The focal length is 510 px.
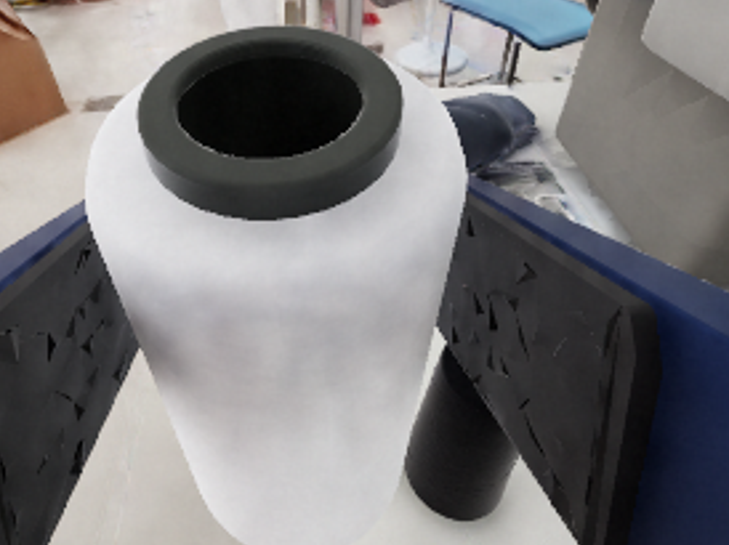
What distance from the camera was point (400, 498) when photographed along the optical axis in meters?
0.308

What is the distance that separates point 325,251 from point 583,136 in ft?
1.686

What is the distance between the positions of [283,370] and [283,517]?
2.19 inches

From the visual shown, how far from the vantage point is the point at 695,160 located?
0.376 meters

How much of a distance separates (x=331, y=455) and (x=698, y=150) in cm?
38.6

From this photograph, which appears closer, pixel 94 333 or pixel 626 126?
pixel 94 333

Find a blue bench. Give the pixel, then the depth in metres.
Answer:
[522, 1], 1.718 metres

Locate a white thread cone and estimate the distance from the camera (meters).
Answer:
(208, 206), 0.045 meters

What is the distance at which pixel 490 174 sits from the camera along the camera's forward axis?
493 millimetres

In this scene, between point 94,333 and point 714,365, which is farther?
point 94,333

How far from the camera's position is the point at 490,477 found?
0.268 m

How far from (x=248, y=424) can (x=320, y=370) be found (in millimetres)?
16

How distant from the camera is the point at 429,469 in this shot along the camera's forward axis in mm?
281

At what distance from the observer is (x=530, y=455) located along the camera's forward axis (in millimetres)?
62

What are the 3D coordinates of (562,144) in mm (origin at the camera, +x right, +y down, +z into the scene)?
(190, -138, 539)

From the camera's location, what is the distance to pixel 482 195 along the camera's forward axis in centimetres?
7.2

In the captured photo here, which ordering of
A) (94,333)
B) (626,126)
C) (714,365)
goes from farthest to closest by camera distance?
(626,126) → (94,333) → (714,365)

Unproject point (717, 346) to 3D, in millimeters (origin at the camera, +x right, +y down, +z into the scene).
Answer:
(22, 4, 38)

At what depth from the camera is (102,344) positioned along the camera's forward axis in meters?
0.063
